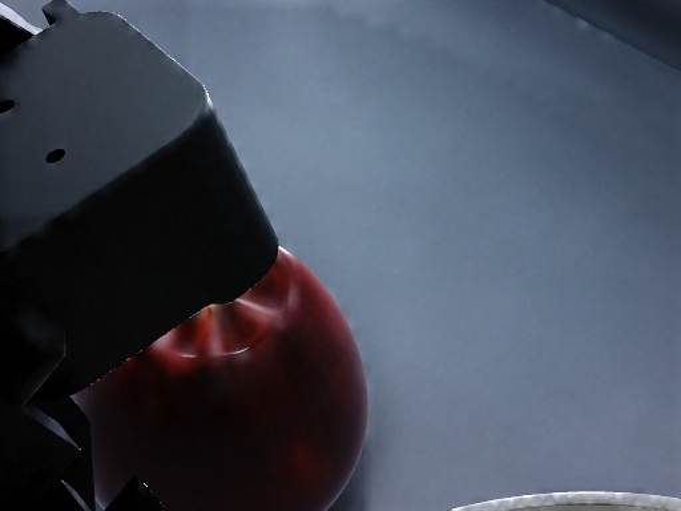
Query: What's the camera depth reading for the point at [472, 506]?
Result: 16.4 inches
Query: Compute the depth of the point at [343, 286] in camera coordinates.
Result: 25.6 inches
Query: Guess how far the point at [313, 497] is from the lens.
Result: 22.5 inches
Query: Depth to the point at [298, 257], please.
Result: 25.8 inches
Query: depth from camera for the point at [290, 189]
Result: 26.4 inches
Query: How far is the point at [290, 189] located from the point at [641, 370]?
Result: 4.5 inches
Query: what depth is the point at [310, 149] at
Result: 26.8 inches
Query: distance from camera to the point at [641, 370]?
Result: 24.9 inches
